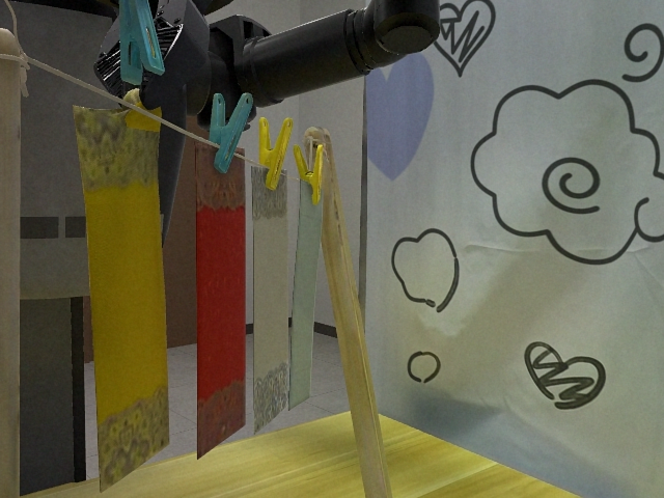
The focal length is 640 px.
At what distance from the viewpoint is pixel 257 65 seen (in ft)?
2.790

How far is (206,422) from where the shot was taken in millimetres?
430

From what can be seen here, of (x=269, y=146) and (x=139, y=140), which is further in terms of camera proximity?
(x=269, y=146)

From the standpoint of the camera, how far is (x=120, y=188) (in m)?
0.365

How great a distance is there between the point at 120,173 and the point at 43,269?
407 mm

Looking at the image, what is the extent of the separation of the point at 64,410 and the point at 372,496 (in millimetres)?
542

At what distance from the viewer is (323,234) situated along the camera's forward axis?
2.149ft

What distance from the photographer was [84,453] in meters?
0.998

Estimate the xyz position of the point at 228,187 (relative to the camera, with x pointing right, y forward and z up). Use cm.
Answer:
(-7.2, 44.7, 4.3)

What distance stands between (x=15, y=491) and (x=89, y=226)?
133 mm

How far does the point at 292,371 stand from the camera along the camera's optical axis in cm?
57.6

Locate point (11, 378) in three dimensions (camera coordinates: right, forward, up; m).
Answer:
(-0.133, 0.268, -0.054)

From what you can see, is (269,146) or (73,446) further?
(73,446)

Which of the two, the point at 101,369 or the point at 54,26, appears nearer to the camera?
the point at 101,369

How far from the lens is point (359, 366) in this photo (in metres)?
0.651

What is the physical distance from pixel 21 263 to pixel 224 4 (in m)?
0.401

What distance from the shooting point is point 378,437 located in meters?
0.651
